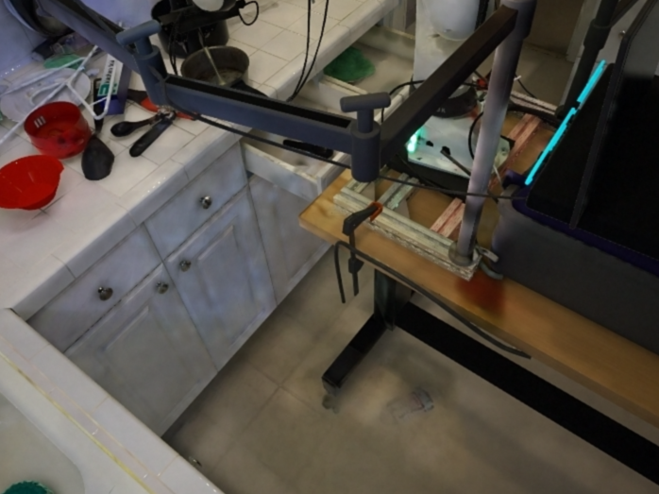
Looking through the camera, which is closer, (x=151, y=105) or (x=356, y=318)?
(x=151, y=105)

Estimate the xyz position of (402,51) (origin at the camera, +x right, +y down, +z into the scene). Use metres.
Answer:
(0.223, -0.596, 1.649)

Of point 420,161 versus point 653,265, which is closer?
point 653,265

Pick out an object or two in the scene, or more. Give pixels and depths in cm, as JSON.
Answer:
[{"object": "white clothes hanger", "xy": [53, 71], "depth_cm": 134.4}, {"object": "black utensil", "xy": [148, 135], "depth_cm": 119.8}, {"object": "cabinet door", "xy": [228, 281], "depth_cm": 153.6}, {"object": "red bowl", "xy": [24, 174], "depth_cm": 112.2}]

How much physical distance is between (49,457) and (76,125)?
0.66 metres

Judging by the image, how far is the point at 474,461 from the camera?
162.5cm

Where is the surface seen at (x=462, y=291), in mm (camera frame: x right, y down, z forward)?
(236, 79, 955)

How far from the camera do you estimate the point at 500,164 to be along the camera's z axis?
1065mm

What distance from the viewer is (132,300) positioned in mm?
1229

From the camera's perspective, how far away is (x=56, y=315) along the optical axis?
1059 millimetres

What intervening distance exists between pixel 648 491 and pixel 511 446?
1.282 ft

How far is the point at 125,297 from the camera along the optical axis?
3.968 ft

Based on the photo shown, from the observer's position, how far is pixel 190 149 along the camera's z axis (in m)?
1.18

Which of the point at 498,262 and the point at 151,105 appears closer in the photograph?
the point at 498,262

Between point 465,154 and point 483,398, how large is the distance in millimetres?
1003

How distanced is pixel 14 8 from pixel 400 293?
4.087 feet

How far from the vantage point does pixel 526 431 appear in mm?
1673

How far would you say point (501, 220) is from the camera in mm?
889
